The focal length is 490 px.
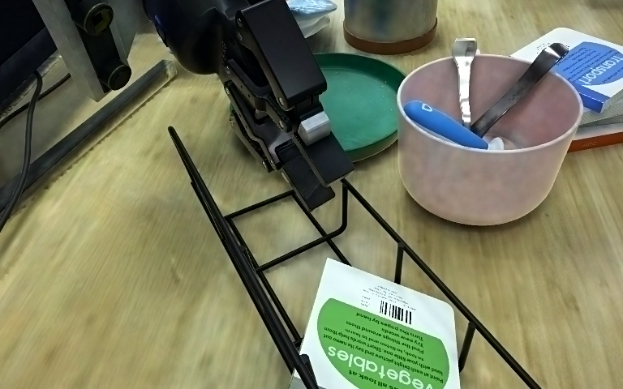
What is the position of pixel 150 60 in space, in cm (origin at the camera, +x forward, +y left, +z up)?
(62.5, 20.7, 17.3)

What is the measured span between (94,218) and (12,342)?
119mm

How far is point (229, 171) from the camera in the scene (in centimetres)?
45.3

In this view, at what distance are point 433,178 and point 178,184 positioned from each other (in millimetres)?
231

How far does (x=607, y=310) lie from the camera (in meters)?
0.318

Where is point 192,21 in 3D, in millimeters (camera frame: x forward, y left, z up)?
(297, 73, 106)

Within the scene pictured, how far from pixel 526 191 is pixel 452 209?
0.051 metres

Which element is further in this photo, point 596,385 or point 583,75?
point 583,75

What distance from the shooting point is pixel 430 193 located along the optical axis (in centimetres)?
35.9

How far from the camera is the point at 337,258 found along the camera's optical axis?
36.8cm

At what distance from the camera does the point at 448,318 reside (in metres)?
0.309

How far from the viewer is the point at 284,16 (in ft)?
0.866

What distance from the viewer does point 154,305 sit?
35.2 centimetres

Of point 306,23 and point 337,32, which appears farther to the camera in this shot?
point 337,32

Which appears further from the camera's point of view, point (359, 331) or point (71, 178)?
point (71, 178)

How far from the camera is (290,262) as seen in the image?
369 mm

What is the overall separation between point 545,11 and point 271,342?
559 millimetres
